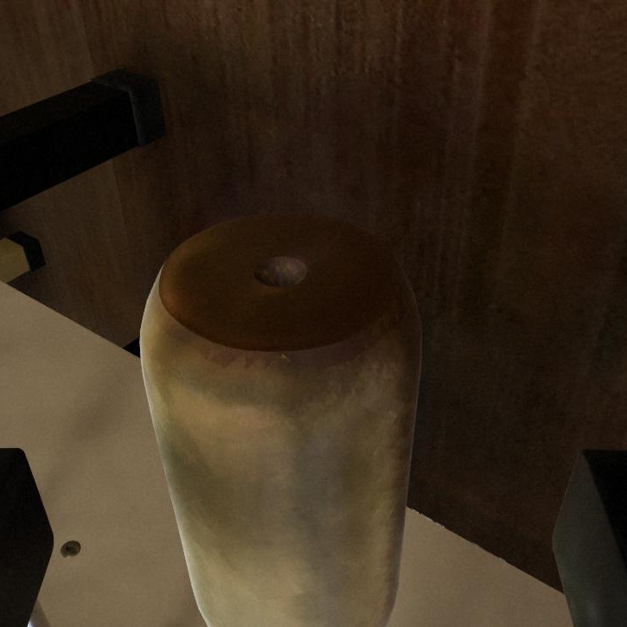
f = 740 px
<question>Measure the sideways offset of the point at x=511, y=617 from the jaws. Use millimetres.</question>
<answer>I'd say 126 millimeters right.</answer>
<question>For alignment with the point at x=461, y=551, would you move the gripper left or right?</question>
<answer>Right for the point at x=461, y=551.</answer>
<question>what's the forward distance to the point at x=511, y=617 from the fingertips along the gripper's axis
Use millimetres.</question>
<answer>Around 183 millimeters forward.</answer>
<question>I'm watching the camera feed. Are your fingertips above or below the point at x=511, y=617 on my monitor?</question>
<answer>The fingertips appear above the point at x=511, y=617 in the 2D image.</answer>
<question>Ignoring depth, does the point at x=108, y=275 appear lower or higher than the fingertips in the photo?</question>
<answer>In the photo, the point at x=108, y=275 appears higher than the fingertips.</answer>
